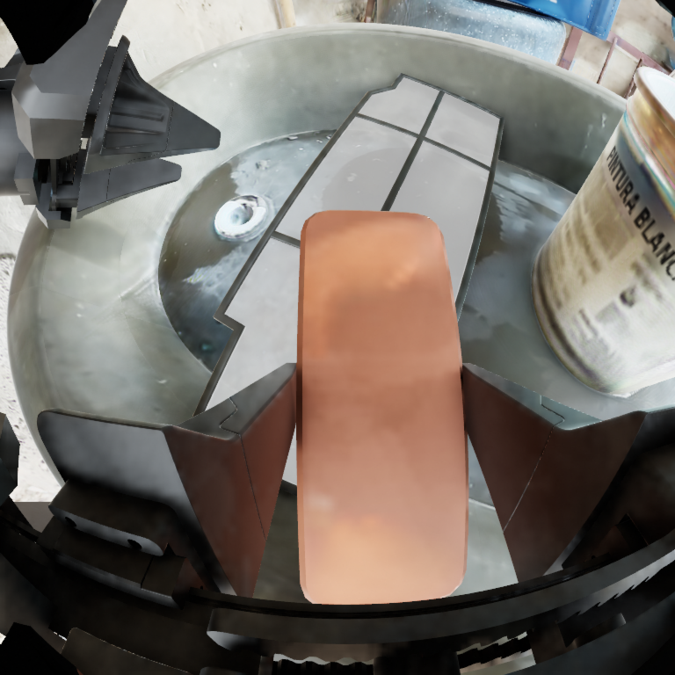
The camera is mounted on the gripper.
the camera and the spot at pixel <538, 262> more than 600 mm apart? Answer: nope
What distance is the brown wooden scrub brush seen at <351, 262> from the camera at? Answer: 111 mm from the camera.
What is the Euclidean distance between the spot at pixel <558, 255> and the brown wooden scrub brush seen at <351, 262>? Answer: Roughly 180 mm.
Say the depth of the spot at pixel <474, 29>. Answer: I'd say 478 mm.
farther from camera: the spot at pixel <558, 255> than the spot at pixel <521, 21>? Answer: nope
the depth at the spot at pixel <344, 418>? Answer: Close to 97 mm.
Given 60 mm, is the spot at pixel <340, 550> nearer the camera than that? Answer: nope
